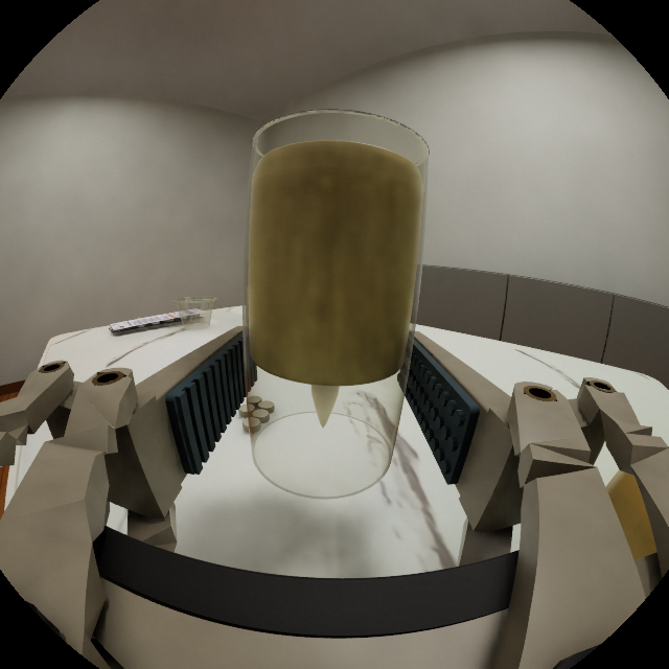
[INFO] the clear plastic cup at pixel (x=191, y=316) vs the cream led candle at pixel (x=366, y=266) farther: The clear plastic cup
